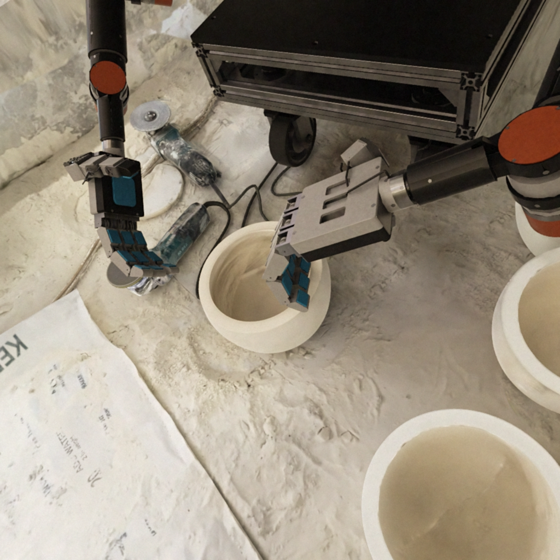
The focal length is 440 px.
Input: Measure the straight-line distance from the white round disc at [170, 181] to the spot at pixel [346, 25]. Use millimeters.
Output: Around 623 mm.
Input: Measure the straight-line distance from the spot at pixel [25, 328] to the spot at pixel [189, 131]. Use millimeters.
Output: Around 661 mm.
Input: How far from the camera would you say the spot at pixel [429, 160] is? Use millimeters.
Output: Around 450 mm.
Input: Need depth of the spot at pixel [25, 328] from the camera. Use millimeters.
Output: Around 983 mm.
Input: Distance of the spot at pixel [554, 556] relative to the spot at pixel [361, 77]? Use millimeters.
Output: Around 660 mm.
